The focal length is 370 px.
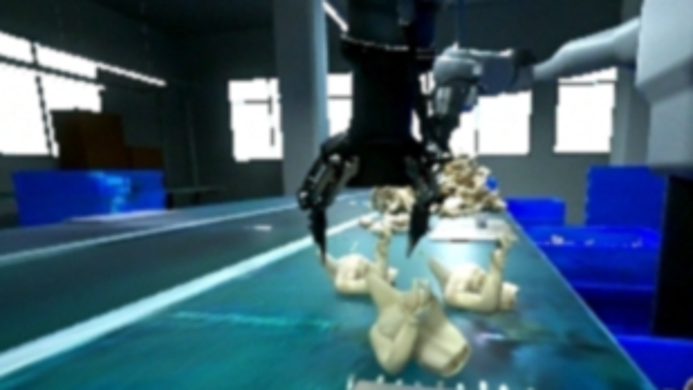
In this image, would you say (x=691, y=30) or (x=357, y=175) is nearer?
(x=357, y=175)

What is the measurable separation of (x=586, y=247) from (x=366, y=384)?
102.3 centimetres

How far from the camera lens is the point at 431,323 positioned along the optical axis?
0.225 meters

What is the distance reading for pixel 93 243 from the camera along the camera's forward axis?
0.782 m

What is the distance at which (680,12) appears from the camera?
0.577 metres

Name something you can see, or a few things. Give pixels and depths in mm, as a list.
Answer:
- cream figure torso [344,276]: 372 mm

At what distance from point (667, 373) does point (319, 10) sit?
1869 millimetres

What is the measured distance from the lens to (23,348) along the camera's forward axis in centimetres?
29.7

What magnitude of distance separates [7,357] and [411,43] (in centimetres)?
33.7

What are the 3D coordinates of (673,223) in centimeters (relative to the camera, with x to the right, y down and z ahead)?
(61.8, 5.2, 60.9)

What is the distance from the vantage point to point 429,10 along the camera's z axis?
24.4 cm

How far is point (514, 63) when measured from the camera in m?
0.964

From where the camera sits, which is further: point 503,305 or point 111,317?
point 111,317

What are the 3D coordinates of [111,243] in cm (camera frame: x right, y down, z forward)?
(-44.9, 10.6, 81.4)

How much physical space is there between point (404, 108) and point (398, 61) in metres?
0.038

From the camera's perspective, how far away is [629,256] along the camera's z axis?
915mm

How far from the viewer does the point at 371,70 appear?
0.861 ft

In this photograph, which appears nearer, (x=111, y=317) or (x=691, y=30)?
(x=111, y=317)
